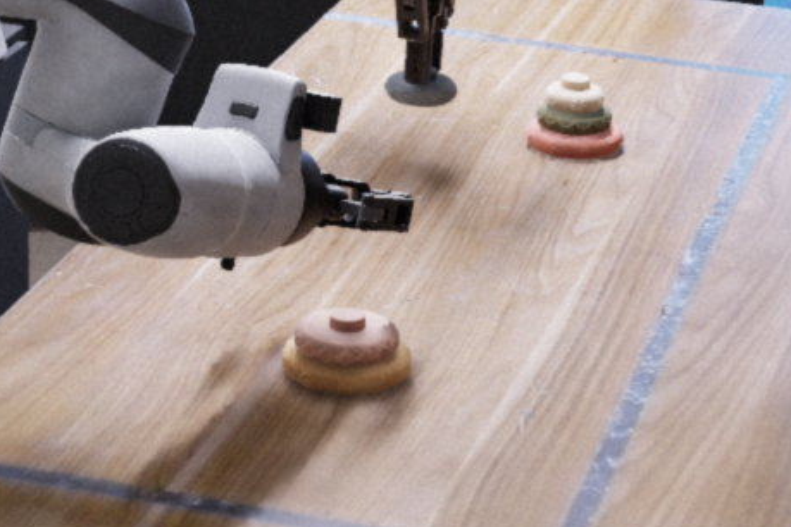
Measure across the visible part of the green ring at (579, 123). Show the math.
Actual size ≈ 6.5 cm
Opposite edges: (537, 118), (611, 120)
Apparent size = √((611 - 537)² + (120 - 118)²) = 74 px
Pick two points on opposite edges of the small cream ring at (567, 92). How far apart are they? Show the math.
Actual size ≈ 5.1 cm
Opposite edges: (544, 93), (602, 93)
Apparent size = 602 - 544 = 58 px
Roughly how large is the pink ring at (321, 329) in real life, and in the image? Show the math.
Actual size ≈ 7.5 cm
Opposite edges: (295, 337), (399, 337)
Apparent size = 399 - 295 = 104 px
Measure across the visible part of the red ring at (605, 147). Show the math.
Actual size ≈ 8.4 cm
Opposite edges: (525, 136), (621, 142)
Apparent size = √((621 - 525)² + (142 - 136)²) = 96 px
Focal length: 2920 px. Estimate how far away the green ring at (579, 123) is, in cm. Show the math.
Depth = focal length × actual size / apparent size = 2920 × 6.5 / 74 = 256.5 cm
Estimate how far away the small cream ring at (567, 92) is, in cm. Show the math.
Depth = focal length × actual size / apparent size = 2920 × 5.1 / 58 = 256.8 cm
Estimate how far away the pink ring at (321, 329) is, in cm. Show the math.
Depth = focal length × actual size / apparent size = 2920 × 7.5 / 104 = 210.6 cm
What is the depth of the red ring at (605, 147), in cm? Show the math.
Depth = focal length × actual size / apparent size = 2920 × 8.4 / 96 = 255.5 cm
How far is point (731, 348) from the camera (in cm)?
218.9
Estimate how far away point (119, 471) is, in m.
1.962
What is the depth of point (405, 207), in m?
2.088
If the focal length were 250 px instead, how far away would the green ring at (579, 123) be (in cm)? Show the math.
Depth = focal length × actual size / apparent size = 250 × 6.5 / 74 = 22.0 cm
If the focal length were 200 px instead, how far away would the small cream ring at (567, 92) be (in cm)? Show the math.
Depth = focal length × actual size / apparent size = 200 × 5.1 / 58 = 17.6 cm
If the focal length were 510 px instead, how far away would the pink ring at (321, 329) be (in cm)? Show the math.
Depth = focal length × actual size / apparent size = 510 × 7.5 / 104 = 36.8 cm
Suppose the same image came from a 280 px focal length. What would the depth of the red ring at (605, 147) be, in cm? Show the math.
Depth = focal length × actual size / apparent size = 280 × 8.4 / 96 = 24.5 cm
